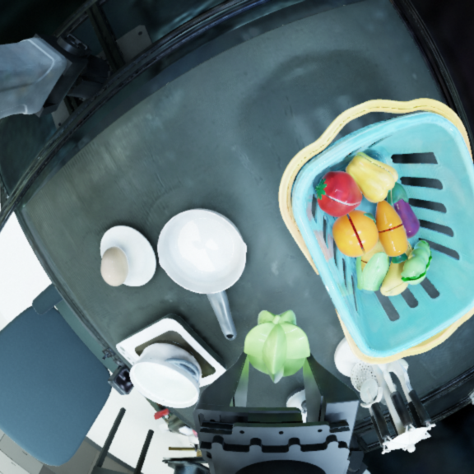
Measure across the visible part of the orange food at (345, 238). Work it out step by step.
Physical span ≈ 5.2 cm
Edges: (336, 218), (353, 257)
Span in the image = sqrt((353 - 336)^2 + (257 - 218)^2) = 43 px
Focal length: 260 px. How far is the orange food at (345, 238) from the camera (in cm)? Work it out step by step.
Depth = focal length * physical span / span in the image = 260 * 5.2 / 43 = 31.4 cm
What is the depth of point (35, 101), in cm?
14.4
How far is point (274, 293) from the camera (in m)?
0.38
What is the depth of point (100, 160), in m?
0.31
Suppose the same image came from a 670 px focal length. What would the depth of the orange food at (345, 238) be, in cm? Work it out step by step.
Depth = focal length * physical span / span in the image = 670 * 5.2 / 43 = 81.0 cm
